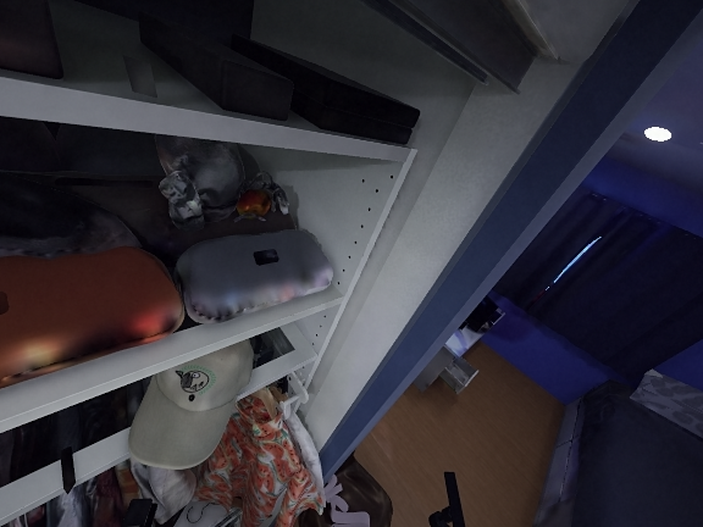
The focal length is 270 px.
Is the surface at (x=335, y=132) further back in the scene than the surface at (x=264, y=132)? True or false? true
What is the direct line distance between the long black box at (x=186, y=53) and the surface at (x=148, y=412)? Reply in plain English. Straight-line distance, the long black box at (x=186, y=53) to the surface at (x=148, y=412): 47.8 cm.
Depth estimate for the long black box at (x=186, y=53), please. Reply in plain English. Looking through the camera, the long black box at (x=186, y=53) is about 22.9 cm away.
